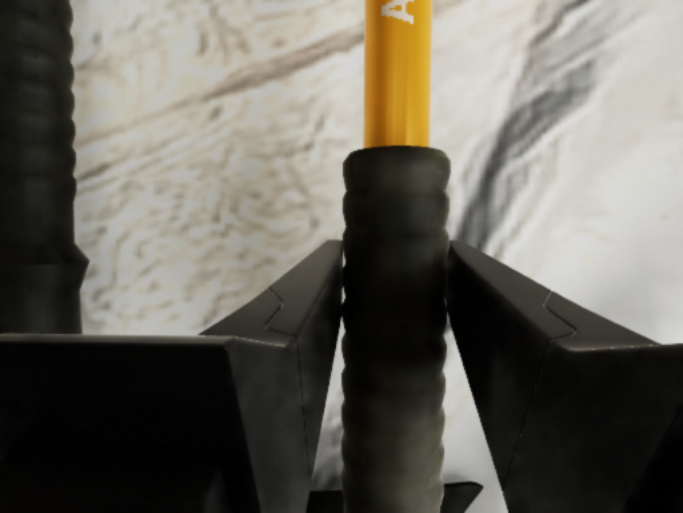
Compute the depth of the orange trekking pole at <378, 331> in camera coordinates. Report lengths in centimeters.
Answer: Around 9.4 centimeters.
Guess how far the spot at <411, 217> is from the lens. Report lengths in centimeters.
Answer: The camera is 9.2 centimeters from the spot at <411, 217>.
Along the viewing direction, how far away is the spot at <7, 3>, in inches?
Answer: That's 4.5 inches.
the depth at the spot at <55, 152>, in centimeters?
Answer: Maybe 12.3 centimeters.
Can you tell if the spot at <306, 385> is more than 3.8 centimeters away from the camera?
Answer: Yes.
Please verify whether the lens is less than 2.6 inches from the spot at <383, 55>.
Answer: No.
